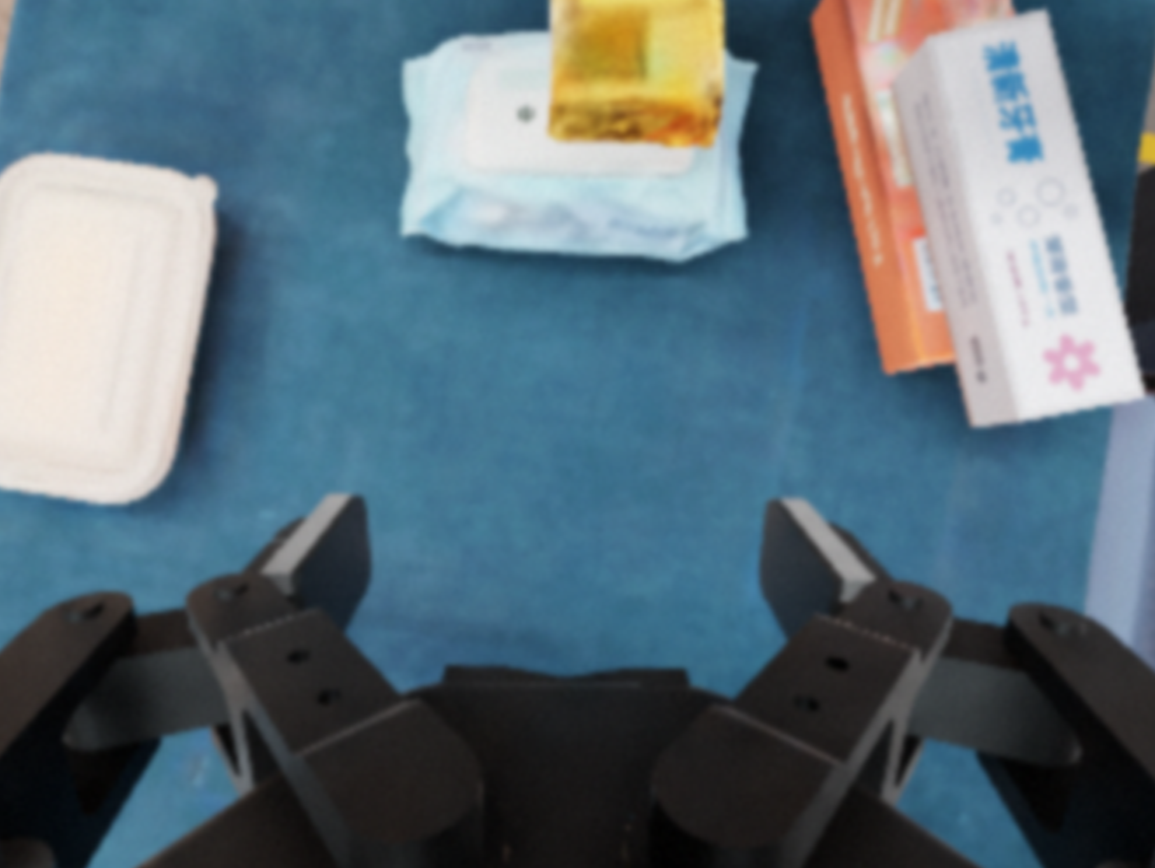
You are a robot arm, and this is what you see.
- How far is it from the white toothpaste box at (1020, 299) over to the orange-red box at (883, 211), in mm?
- About 88 millimeters.
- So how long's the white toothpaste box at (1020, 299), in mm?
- About 192 millimeters.
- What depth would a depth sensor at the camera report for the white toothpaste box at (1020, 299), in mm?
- About 326 millimeters.
